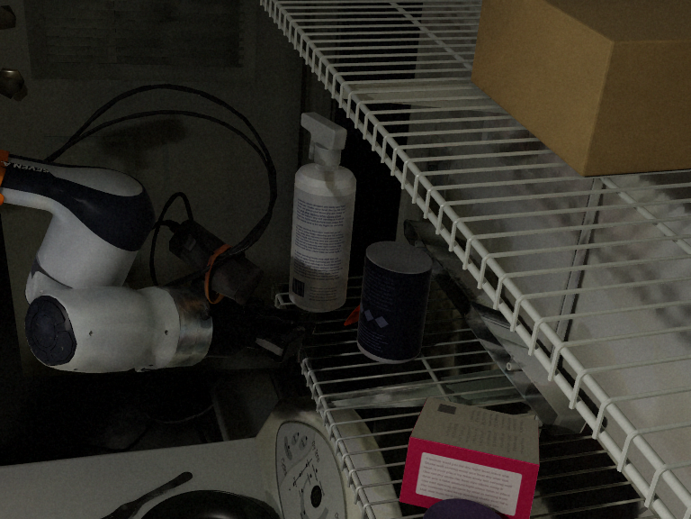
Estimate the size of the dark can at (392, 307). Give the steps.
Actual size ~ 15.1 cm
Opposite edges: (386, 362), (401, 242)
Apparent size = sqrt((401 - 386)**2 + (362 - 242)**2) = 121 px
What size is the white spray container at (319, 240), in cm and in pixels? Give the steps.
Actual size ~ 26.0 cm
Opposite edges: (313, 311), (331, 120)
Apparent size = sqrt((331 - 313)**2 + (311 - 120)**2) = 192 px
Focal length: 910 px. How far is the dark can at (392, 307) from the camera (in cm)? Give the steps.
Distance = focal length * actual size / apparent size = 910 * 15.1 / 121 = 113.6 cm
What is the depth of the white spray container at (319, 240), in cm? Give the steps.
Distance = focal length * actual size / apparent size = 910 * 26.0 / 192 = 123.2 cm
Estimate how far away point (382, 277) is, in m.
1.077
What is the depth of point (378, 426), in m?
1.931
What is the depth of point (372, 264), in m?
1.080
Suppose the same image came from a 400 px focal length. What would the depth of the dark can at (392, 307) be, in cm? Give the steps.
Distance = focal length * actual size / apparent size = 400 * 15.1 / 121 = 49.9 cm
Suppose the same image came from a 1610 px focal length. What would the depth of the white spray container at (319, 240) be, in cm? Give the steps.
Distance = focal length * actual size / apparent size = 1610 * 26.0 / 192 = 218.0 cm
